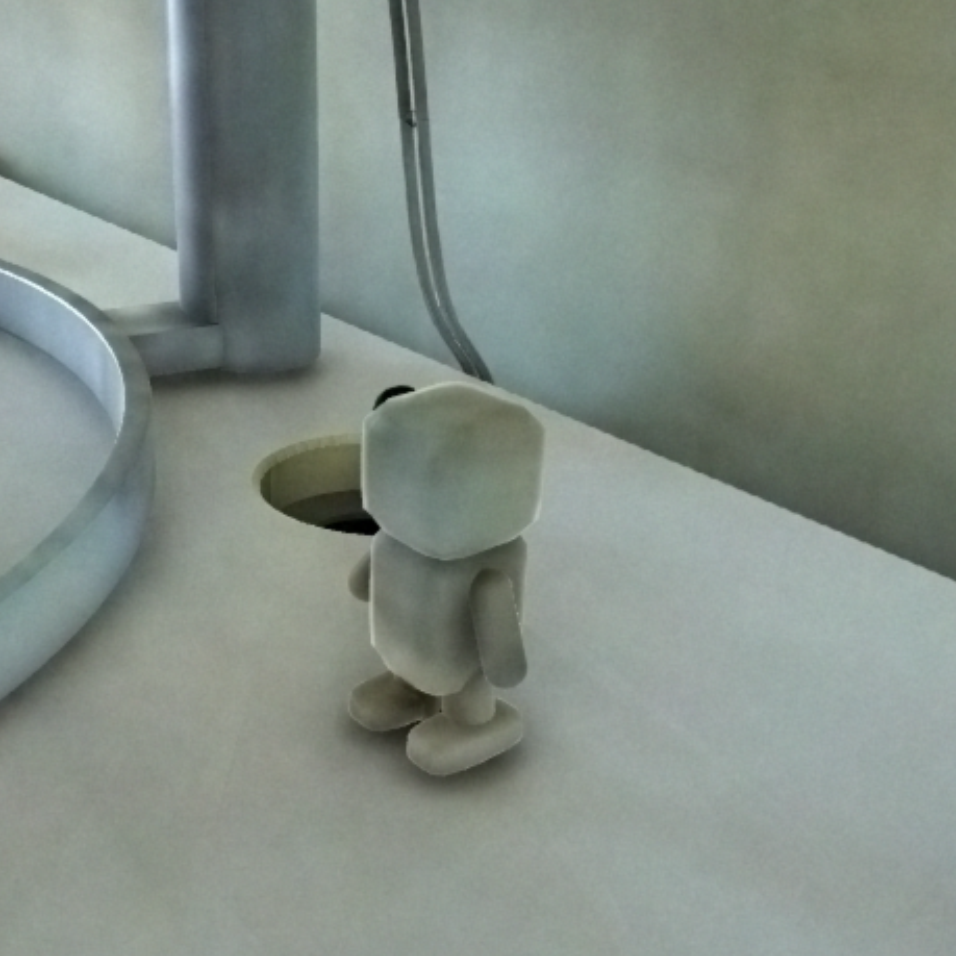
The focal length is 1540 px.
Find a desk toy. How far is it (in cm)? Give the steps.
Position in the image: (455, 632)
Opposite edges: (425, 770), (458, 381)
Span in the image = √((458 - 425)² + (770 - 381)²) = 390 px
True span ≈ 7.2 cm
Depth = focal length × true span / span in the image = 1540 × 7.2 / 390 = 28.4 cm
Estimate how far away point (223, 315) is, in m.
0.475
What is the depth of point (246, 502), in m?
0.398
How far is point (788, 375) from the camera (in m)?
0.422
